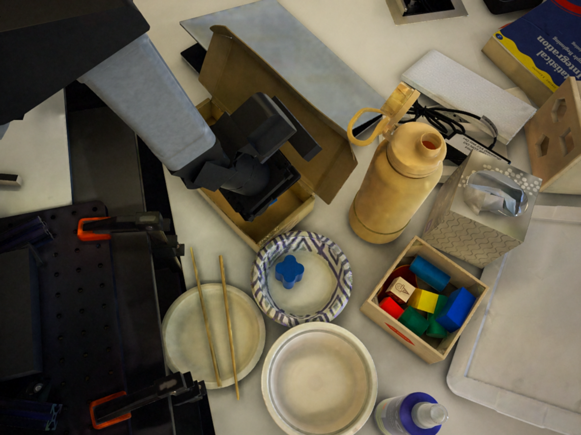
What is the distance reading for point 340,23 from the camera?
953 mm

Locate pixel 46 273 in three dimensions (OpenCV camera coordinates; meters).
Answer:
(-0.291, 0.067, 0.562)

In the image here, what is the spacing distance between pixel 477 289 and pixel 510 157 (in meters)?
0.294

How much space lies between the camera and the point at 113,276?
569 millimetres

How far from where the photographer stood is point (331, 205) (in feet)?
2.601

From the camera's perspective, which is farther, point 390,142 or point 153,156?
point 153,156

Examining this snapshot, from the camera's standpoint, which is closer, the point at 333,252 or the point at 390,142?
the point at 390,142

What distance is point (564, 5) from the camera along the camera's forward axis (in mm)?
941

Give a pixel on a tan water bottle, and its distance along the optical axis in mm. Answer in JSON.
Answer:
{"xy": [377, 197], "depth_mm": 640}

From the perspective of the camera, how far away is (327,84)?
33.03 inches

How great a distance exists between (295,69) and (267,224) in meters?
0.288

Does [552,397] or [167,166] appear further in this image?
[552,397]

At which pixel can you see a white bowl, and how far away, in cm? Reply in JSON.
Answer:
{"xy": [313, 360], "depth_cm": 68.6}

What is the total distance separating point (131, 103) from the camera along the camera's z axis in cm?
35.7

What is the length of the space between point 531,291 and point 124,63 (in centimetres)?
63.9

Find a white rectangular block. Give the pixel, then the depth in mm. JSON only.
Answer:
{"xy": [499, 108], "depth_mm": 849}

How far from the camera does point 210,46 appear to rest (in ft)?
2.491

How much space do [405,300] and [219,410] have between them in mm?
306

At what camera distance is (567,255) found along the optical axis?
27.59 inches

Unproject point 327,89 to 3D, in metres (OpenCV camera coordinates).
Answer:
(0.066, -0.228, 0.833)
